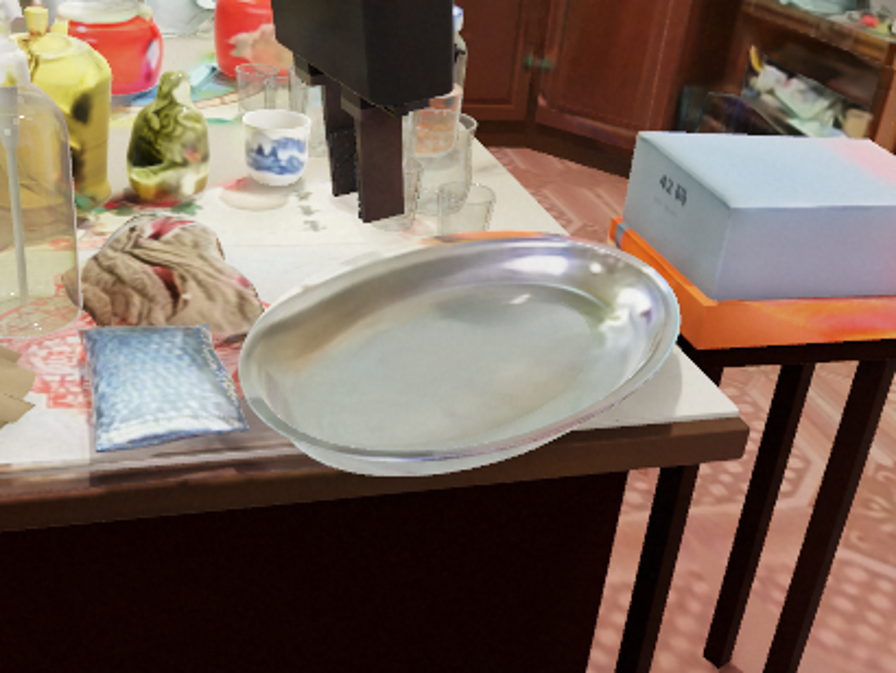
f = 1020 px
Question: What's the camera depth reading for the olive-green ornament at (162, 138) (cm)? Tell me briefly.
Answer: 88.0 centimeters from the camera.

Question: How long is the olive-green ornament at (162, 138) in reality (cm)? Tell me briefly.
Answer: Approximately 11.2 centimeters.

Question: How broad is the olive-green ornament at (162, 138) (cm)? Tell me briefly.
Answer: Around 6.7 centimeters, I'd say.

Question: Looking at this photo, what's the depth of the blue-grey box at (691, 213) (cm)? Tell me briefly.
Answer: Roughly 80.2 centimeters.

